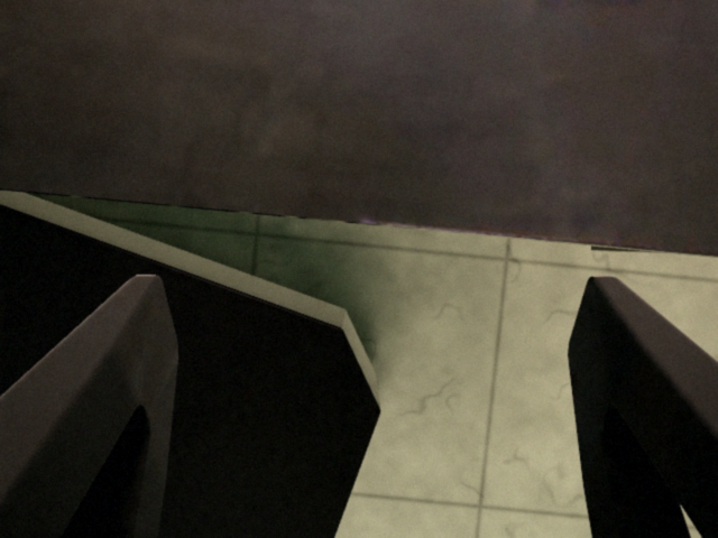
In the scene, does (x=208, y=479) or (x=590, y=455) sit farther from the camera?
(x=208, y=479)

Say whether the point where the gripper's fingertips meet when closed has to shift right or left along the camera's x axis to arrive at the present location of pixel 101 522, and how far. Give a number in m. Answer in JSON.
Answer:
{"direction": "left", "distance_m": 0.029}

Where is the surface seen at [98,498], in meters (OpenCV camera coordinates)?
(-0.028, 0.024, 0.080)

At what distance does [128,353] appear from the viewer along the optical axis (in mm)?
75

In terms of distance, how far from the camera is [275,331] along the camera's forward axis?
0.707 meters

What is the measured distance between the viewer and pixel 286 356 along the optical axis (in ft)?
2.321

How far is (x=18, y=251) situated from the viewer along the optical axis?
70.4 cm

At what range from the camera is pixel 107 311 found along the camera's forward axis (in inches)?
3.05

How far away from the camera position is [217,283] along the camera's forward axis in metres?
0.707

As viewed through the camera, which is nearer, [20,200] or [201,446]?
[201,446]

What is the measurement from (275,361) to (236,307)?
0.063 m

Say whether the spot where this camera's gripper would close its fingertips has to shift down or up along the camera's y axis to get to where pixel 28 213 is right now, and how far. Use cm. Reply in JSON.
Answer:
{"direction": "up", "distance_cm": 5.8}

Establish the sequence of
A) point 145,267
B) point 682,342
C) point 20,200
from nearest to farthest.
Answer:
point 682,342 < point 145,267 < point 20,200

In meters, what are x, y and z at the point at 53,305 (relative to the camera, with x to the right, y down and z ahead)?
(-0.287, 0.034, 0.705)

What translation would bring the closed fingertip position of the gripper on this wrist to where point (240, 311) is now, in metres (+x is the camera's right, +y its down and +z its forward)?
(-0.113, 0.034, 0.614)

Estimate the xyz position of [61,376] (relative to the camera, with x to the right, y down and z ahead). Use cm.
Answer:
(-2.6, 0.9, 6.6)

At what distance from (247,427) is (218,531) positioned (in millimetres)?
104

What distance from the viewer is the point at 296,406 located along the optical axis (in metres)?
0.709

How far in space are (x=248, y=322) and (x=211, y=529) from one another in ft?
0.658

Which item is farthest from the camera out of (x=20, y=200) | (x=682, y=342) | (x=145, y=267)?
(x=20, y=200)

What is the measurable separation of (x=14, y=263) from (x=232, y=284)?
0.203m

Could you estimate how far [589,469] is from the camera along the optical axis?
3.43 inches

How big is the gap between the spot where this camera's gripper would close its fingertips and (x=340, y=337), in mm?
618

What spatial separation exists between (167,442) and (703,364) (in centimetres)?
6.0

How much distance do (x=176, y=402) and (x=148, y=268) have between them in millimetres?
129

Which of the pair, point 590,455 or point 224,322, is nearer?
point 590,455

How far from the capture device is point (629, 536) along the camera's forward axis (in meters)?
0.078
